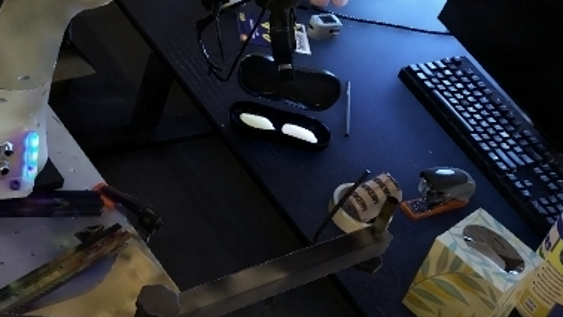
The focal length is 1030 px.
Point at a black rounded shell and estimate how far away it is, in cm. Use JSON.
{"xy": [319, 94], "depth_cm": 167.5}
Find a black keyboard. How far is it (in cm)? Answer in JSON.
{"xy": [526, 167], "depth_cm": 171.5}
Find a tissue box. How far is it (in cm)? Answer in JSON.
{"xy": [468, 283], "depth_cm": 133.6}
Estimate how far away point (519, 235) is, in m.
1.619
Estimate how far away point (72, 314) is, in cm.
121.1
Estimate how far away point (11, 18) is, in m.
1.140
